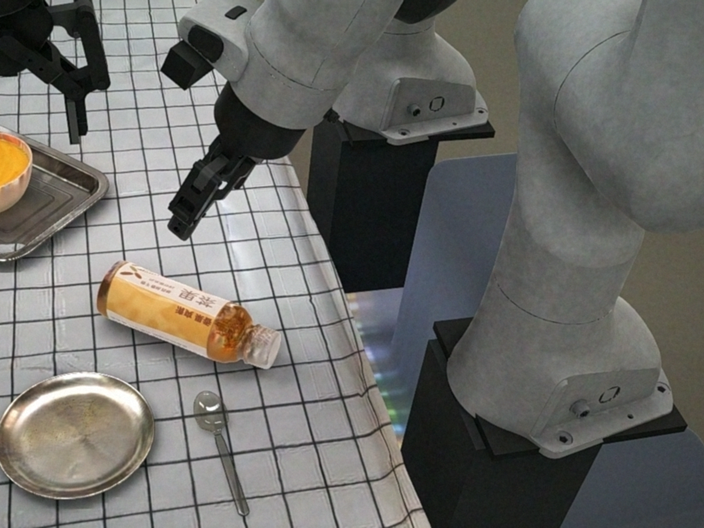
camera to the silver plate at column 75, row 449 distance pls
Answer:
The silver plate at column 75, row 449 sits 774 millimeters from the camera.
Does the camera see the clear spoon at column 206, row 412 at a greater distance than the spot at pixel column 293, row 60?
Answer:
Yes.
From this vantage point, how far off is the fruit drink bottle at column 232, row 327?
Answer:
The distance from the camera to the fruit drink bottle at column 232, row 327 is 832 millimeters.
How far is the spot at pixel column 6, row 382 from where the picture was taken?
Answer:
The spot at pixel column 6, row 382 sits 819 millimeters from the camera.
